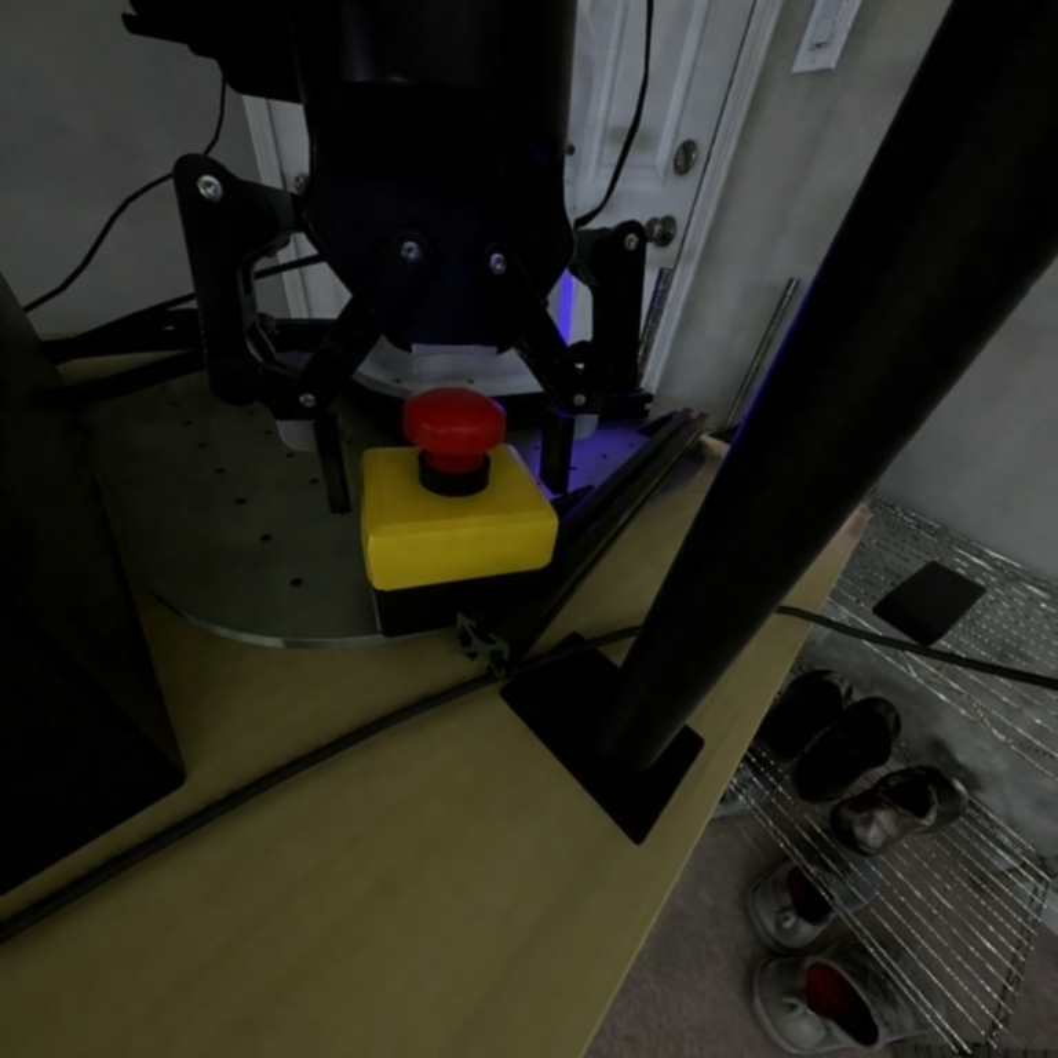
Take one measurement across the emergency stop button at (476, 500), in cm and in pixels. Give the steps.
Actual span: about 7.1 cm
Edges: (361, 523), (539, 488)
Span in pixels = sqrt((539 - 361)^2 + (523 - 488)^2) = 181 px
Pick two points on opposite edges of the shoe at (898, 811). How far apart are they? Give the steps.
Actual span: about 11.5 cm
Edges: (885, 775), (908, 837)
Span in pixels = sqrt((908 - 885)^2 + (837 - 775)^2) = 66 px
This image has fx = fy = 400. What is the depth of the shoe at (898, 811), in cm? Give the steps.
Depth = focal length * actual span / span in pixels = 400 * 11.5 / 66 = 69.7 cm
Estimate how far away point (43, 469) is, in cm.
13.4
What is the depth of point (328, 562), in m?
0.197
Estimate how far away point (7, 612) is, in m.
0.073
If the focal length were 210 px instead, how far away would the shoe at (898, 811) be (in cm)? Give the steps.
Depth = focal length * actual span / span in pixels = 210 * 11.5 / 66 = 36.6 cm
